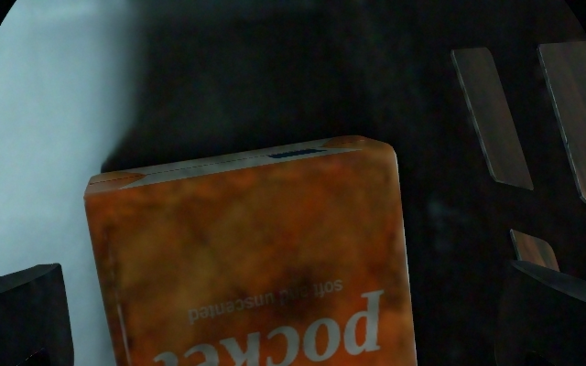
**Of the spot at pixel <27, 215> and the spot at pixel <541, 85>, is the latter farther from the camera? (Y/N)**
N

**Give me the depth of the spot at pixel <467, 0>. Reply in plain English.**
It's roughly 11 cm from the lens.

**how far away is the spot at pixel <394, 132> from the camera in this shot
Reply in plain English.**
The spot at pixel <394, 132> sits about 14 cm away.

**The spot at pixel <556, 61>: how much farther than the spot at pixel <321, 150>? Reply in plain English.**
I'd say 6 cm.

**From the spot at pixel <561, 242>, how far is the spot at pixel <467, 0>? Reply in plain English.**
I get 4 cm.

